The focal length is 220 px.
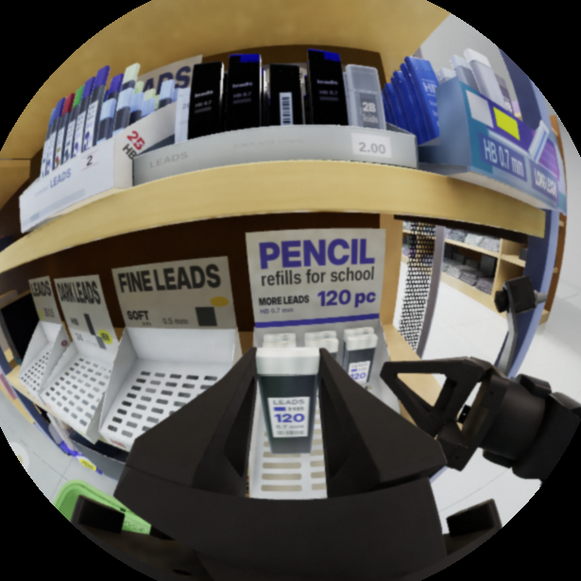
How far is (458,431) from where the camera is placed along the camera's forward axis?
0.320 ft

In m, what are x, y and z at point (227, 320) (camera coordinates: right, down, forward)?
(-0.073, 0.035, 0.246)

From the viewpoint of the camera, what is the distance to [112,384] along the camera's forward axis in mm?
206

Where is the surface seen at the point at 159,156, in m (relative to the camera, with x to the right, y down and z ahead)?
(-0.074, -0.076, 0.093)

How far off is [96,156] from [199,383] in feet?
0.836

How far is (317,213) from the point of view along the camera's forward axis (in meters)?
0.369

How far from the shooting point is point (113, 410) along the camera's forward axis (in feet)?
0.618

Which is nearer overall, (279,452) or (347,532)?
(347,532)

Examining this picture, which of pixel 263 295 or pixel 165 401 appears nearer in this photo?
pixel 263 295

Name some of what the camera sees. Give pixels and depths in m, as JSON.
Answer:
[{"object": "black tube", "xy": [328, 89], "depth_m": 0.089}, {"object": "blue display box", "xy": [487, 157], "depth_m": 0.062}, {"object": "empty white display box", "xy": [74, 392], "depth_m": 0.197}]

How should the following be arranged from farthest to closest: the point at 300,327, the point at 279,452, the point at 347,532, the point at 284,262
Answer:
the point at 300,327 > the point at 284,262 > the point at 279,452 > the point at 347,532

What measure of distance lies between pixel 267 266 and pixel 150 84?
0.288m

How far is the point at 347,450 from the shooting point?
7.6cm

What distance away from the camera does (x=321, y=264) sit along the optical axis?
20.0cm

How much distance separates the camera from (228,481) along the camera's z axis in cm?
4.9

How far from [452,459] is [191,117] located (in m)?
0.262

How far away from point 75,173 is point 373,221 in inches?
16.32

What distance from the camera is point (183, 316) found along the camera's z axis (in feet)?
0.803
